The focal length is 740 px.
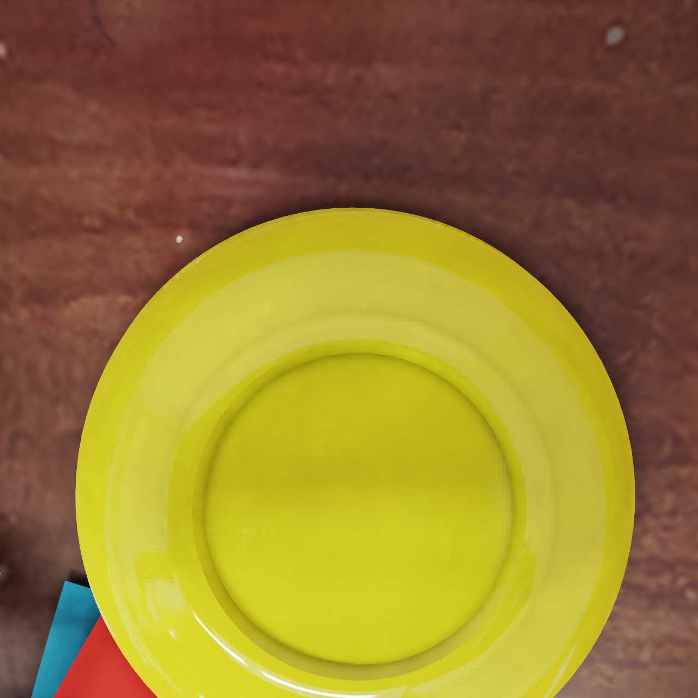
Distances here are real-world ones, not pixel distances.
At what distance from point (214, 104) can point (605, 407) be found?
107mm

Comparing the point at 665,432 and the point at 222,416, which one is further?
the point at 665,432

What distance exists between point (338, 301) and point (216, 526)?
40mm

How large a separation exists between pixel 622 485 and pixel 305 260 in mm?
64

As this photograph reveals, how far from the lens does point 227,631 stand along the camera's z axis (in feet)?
0.37

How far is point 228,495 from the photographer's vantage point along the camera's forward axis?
0.12 meters

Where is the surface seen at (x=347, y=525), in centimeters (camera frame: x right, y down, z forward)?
(0.0, 2.7, 11.5)

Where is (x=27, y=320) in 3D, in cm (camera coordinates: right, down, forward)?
(-7.6, -0.7, 17.5)

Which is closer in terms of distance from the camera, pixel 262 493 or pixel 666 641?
pixel 262 493

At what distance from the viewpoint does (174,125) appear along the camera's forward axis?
6.66 inches

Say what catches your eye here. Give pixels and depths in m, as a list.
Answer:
- yellow green bowl (399, 469): 0.116 m

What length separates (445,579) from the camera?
11.5 cm

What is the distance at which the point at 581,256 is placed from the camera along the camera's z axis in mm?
163

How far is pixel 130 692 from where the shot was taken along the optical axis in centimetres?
15.6

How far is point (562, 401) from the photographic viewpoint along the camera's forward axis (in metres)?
0.12

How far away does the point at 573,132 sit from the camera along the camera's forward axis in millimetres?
162

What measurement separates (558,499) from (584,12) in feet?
0.35
